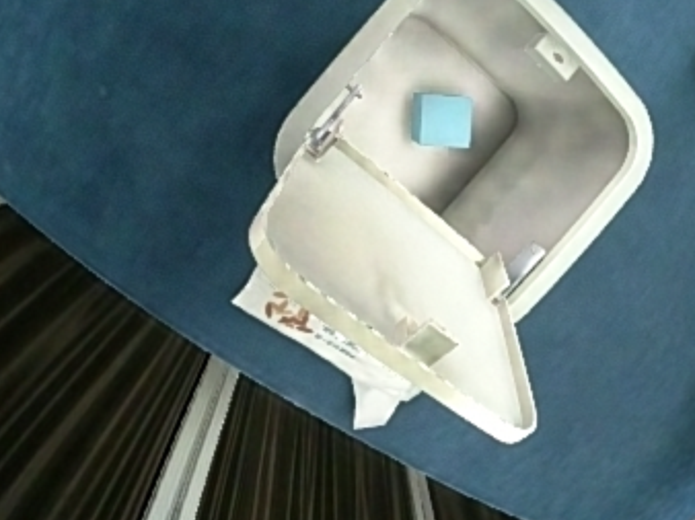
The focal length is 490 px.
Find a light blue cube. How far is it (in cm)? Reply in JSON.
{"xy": [455, 128], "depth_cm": 32.3}
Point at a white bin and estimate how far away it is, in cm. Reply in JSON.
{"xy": [550, 177], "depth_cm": 27.7}
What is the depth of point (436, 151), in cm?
36.4
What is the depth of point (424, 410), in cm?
43.9
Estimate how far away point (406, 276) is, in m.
0.179
